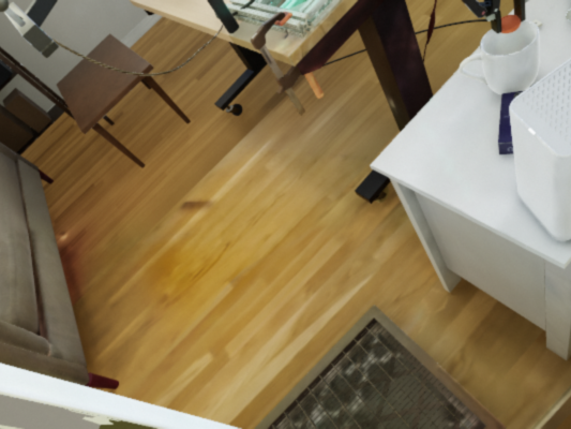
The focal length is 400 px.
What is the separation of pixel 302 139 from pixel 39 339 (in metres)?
1.309

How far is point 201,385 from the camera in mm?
1431

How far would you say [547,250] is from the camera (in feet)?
1.807

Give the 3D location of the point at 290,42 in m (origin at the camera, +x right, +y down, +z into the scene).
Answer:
(0.012, -0.400, 0.941)

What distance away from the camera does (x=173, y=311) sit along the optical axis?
66.34 inches

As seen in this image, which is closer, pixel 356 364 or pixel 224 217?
pixel 356 364

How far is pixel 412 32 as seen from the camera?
1125 millimetres

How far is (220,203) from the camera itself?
6.256 feet

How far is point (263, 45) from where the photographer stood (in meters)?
0.921

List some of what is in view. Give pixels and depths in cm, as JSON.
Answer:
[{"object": "white mug", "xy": [508, 61], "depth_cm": 63.6}]

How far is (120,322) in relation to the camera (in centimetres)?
180.2

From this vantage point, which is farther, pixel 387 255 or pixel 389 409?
pixel 387 255

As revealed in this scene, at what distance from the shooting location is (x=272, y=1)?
3.458 feet

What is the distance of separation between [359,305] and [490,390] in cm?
42.6

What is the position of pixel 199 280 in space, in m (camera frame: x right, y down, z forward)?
(-0.363, 0.278, 1.706)

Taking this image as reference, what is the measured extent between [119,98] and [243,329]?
54.85 inches

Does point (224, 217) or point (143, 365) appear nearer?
point (143, 365)

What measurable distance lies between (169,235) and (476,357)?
141.2 cm
